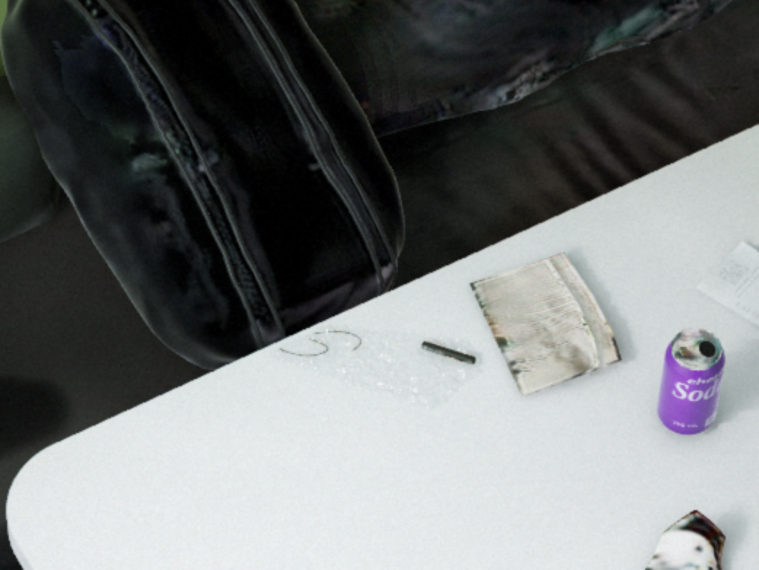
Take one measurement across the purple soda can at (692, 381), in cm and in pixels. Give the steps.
Physical size ≈ 6.5 cm
Endpoints: (661, 376), (721, 386)
Size in the image = sqrt((721 - 661)^2 + (386 - 376)^2) = 61 px
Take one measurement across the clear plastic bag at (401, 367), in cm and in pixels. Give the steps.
Physical size ≈ 21.9 cm
Endpoints: (278, 347), (470, 379)
Size in the image = sqrt((470 - 278)^2 + (379 - 347)^2) = 195 px
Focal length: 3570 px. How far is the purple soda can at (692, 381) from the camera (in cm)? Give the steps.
Distance from the camera = focal length * physical size / size in the image = 3570 * 6.5 / 61 = 380.4 cm
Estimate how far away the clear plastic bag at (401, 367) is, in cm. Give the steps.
Distance from the camera = focal length * physical size / size in the image = 3570 * 21.9 / 195 = 400.9 cm
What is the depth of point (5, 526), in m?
4.140
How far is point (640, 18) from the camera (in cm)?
449.9
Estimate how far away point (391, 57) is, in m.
4.396
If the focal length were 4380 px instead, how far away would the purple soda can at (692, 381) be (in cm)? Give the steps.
Distance from the camera = focal length * physical size / size in the image = 4380 * 6.5 / 61 = 466.7 cm
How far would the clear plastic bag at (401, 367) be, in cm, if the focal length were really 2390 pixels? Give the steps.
Distance from the camera = focal length * physical size / size in the image = 2390 * 21.9 / 195 = 268.4 cm
